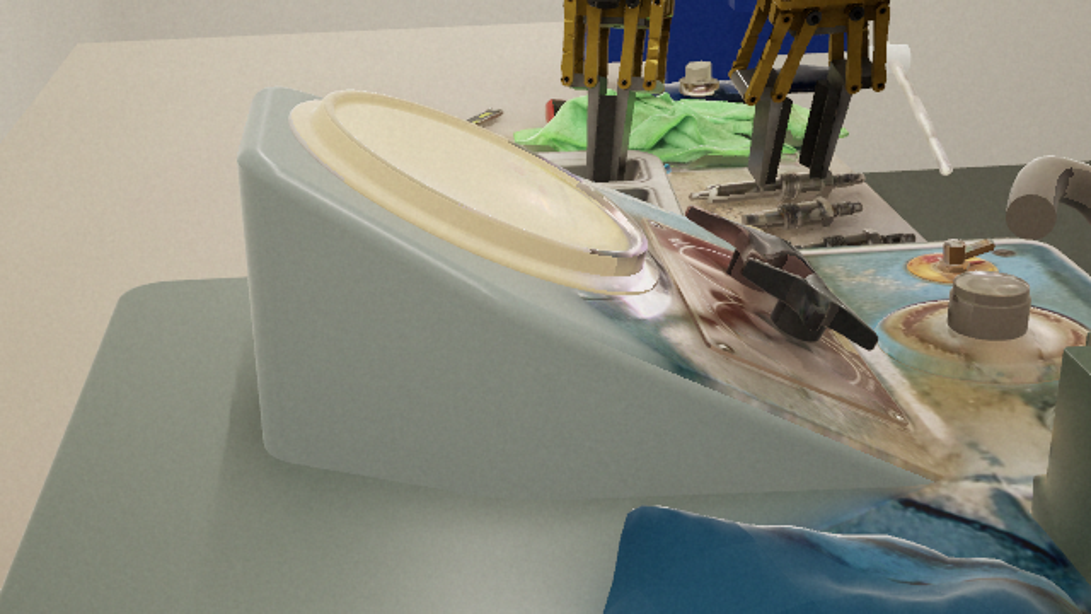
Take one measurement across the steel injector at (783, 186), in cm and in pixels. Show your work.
Real span: about 13.8 cm
Endpoints: (688, 194), (864, 180)
Span in pixels = sqrt((864 - 688)^2 + (194 - 180)^2) = 177 px
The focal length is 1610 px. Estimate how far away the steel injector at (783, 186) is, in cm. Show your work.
Depth = focal length * real span / span in pixels = 1610 * 13.8 / 177 = 125.5 cm
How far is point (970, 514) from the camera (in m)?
0.52
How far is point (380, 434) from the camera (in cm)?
54.2
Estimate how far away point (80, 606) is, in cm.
47.6
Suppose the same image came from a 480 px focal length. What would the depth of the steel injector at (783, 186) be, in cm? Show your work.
Depth = focal length * real span / span in pixels = 480 * 13.8 / 177 = 37.4 cm
